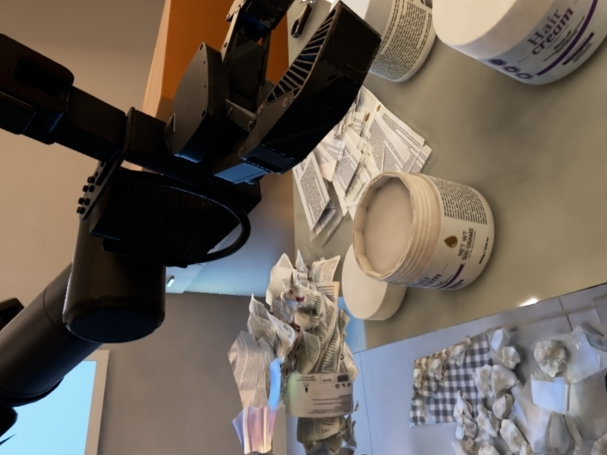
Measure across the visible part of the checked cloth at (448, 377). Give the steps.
Real size ≈ 23.3 cm
Opposite edges: (446, 348), (453, 422)
Size in pixels = √((453 − 446)² + (422 − 348)²) = 74 px
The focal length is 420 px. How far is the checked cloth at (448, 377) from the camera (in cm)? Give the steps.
Depth = focal length × real size / size in pixels = 420 × 23.3 / 74 = 132.2 cm
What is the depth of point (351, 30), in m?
0.19
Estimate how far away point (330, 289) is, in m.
0.55
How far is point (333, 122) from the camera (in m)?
0.21
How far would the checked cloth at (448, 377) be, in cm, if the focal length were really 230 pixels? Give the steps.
Depth = focal length × real size / size in pixels = 230 × 23.3 / 74 = 72.4 cm
